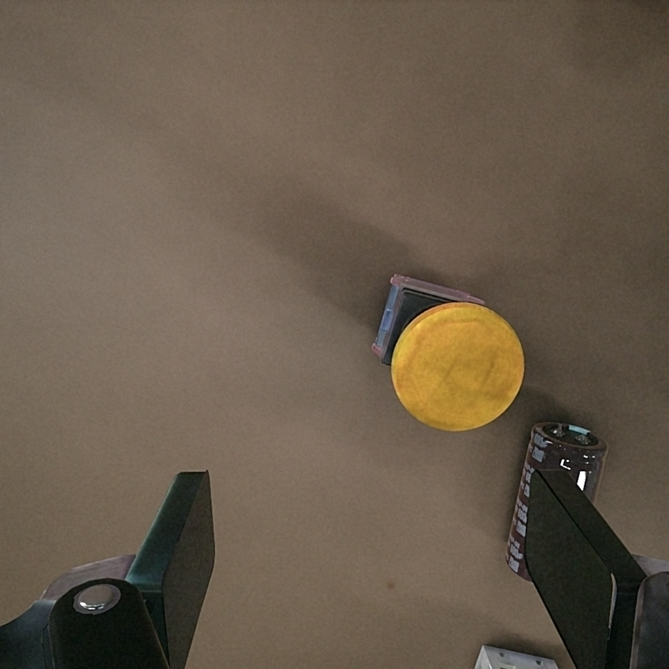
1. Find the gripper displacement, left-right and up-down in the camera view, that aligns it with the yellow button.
Right by 0.030 metres; up by 0.018 metres.
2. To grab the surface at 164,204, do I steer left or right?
Left.
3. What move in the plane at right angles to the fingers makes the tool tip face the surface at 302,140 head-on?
Left by 0.018 metres; up by 0.078 metres.
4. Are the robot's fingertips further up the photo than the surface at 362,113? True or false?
False.
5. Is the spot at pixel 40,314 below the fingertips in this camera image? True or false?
False.
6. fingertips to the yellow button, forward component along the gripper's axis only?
0.051 metres.
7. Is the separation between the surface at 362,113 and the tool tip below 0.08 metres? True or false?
False.
